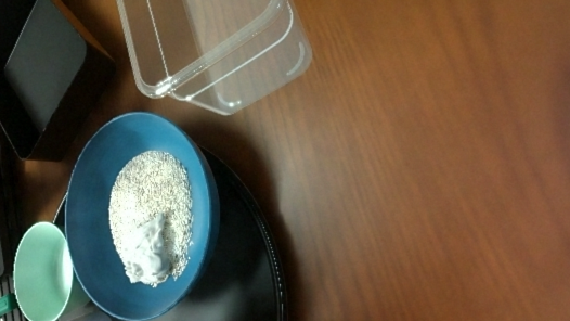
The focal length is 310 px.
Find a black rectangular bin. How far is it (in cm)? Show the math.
Location: (52, 61)
Opposite edges: (1, 125), (70, 12)
Span in the image = √((70 − 1)² + (125 − 12)²) = 132 px
Actual span ≈ 19.2 cm
Depth = focal length × actual span ÷ span in the image = 310 × 19.2 ÷ 132 = 45.1 cm
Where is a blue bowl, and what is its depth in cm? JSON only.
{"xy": [90, 268], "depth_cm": 34.7}
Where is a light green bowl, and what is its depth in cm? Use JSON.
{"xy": [54, 290], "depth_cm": 41.7}
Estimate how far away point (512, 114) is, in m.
0.22
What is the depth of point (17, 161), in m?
0.51
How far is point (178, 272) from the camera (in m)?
0.33
